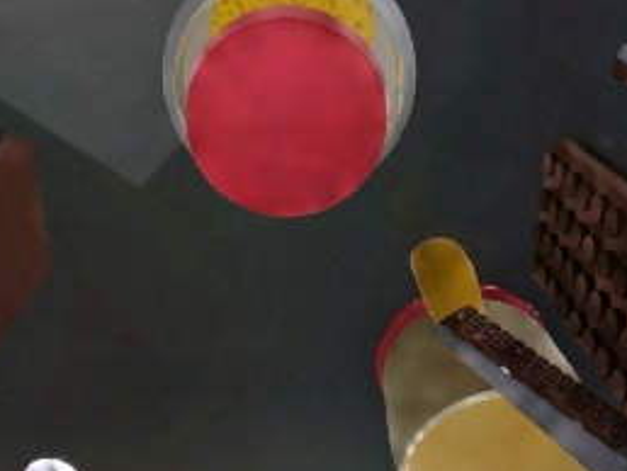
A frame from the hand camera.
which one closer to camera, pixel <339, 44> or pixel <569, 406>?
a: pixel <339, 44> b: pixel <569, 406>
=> a: pixel <339, 44>
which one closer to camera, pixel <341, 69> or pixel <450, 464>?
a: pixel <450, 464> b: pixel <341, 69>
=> b: pixel <341, 69>
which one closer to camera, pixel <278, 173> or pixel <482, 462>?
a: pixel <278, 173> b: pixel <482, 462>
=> a: pixel <278, 173>
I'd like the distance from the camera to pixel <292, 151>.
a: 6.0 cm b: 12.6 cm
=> b: 12.6 cm
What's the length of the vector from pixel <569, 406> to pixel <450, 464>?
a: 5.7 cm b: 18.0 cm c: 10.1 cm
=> b: 18.0 cm
